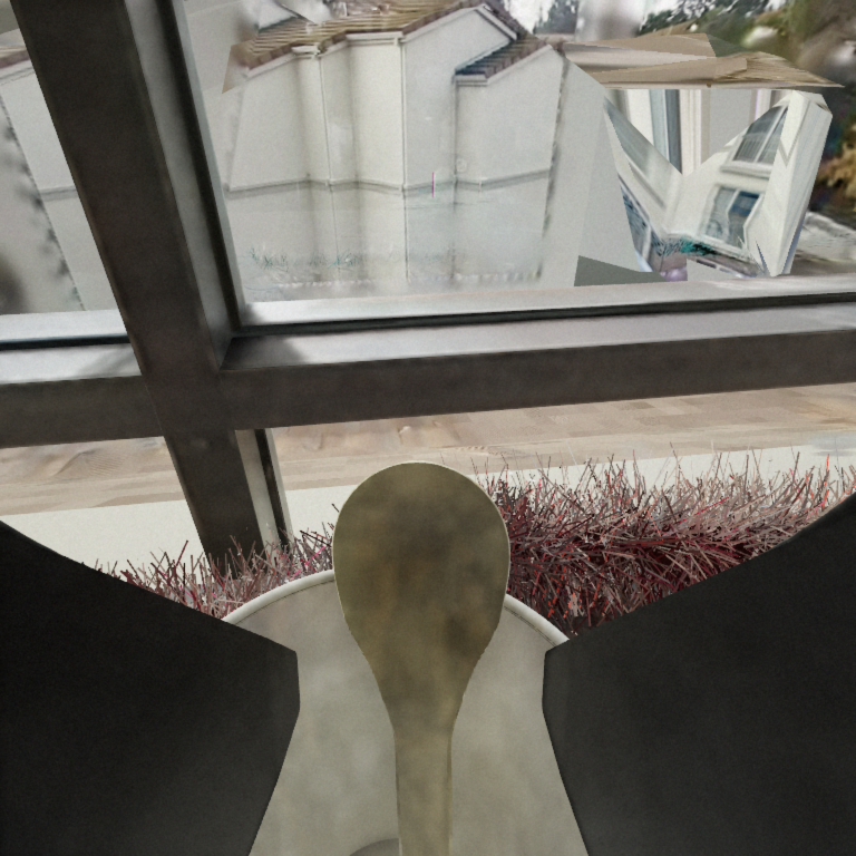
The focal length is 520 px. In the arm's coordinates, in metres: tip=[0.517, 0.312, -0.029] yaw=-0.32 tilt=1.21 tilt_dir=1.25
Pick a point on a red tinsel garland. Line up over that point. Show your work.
Red tinsel garland: pixel (573, 555)
Where the gripper would land: (422, 754)
Gap right in the image ≈ 0.064 m
Gap up in the image ≈ 0.108 m
Image right, in the arm's axes = (cos(yaw), sin(yaw)) = (cos(-0.32), sin(-0.32)) = (0.949, -0.315)
Image up, in the arm's axes = (-sin(yaw), cos(yaw)) = (0.315, 0.949)
Move = gap right · image right + gap up · image up = 0.064 · (0.949, -0.315) + 0.108 · (0.315, 0.949) = (0.095, 0.082) m
Goal = tip + move = (0.517, 0.312) + (0.095, 0.082) = (0.612, 0.394) m
Distance to move = √(0.095² + 0.082²) = 0.125 m
Already lined up (within 0.02 m)? 0.125 ≥ 0.02, so no
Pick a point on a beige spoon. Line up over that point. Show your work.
Beige spoon: pixel (422, 516)
Where the gripper would land: (422, 754)
Gap right in the image ≈ -0.001 m
Gap up in the image ≈ 0.027 m
Image right, in the arm's axes = (cos(yaw), sin(yaw)) = (cos(-0.32), sin(-0.32)) = (0.949, -0.315)
Image up, in the arm's axes = (-sin(yaw), cos(yaw)) = (0.315, 0.949)
Move = gap right · image right + gap up · image up = -0.001 · (0.949, -0.315) + 0.027 · (0.315, 0.949) = (0.008, 0.026) m
Goal = tip + move = (0.517, 0.312) + (0.008, 0.026) = (0.525, 0.338) m
Distance to move = √(0.008² + 0.026²) = 0.027 m
Already lined up (within 0.02 m)? 0.027 ≥ 0.02, so no
